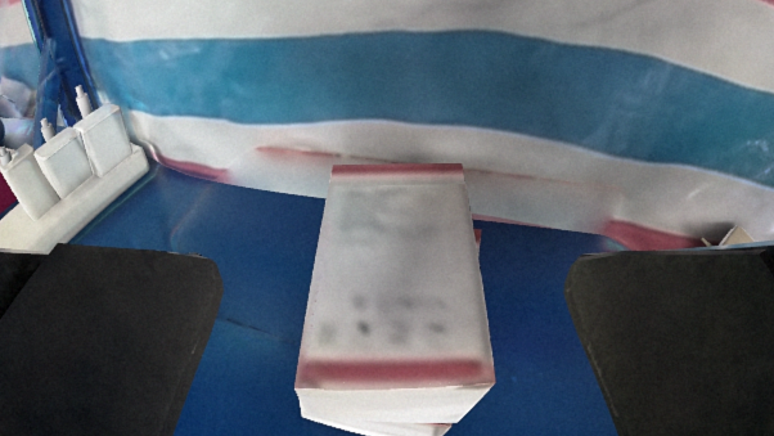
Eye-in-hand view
the white power strip @ column 54, row 181 distance to camera	27 cm
offset to pixel column 170, row 32, gripper frame	left: 16 cm / up: 2 cm / forward: 21 cm
sideways offset of the white power strip @ column 54, row 181 from fingertips	left: 28 cm
end effector approach offset of pixel column 674, row 109	14 cm
